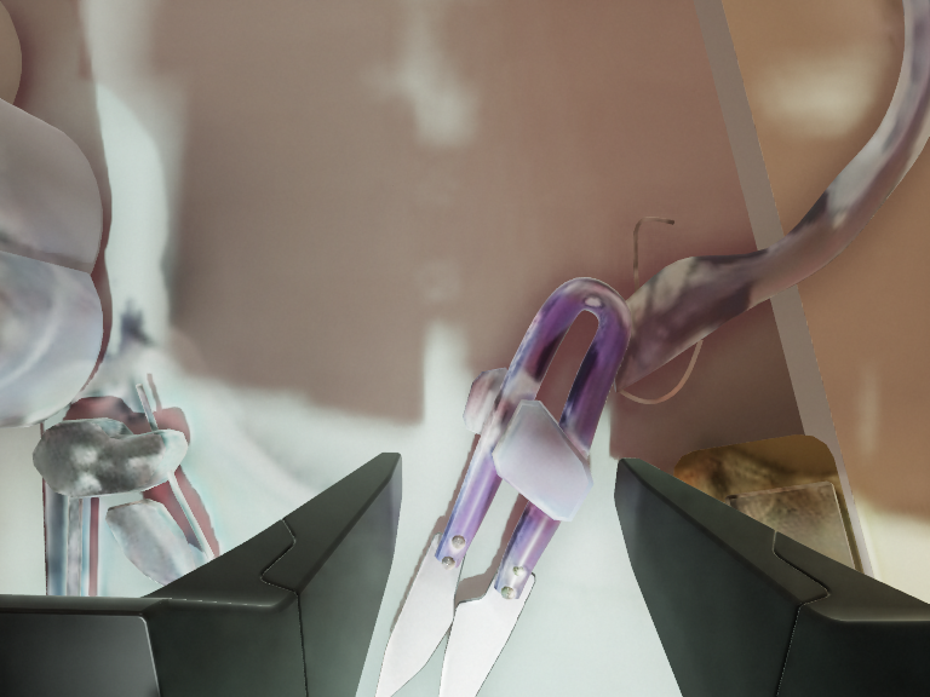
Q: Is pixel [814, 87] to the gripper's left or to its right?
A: right
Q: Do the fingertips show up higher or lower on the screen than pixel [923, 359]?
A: lower
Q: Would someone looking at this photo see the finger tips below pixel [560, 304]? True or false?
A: true
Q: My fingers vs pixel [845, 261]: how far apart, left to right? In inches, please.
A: right by 3.0in
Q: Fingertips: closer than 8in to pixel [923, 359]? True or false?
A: true
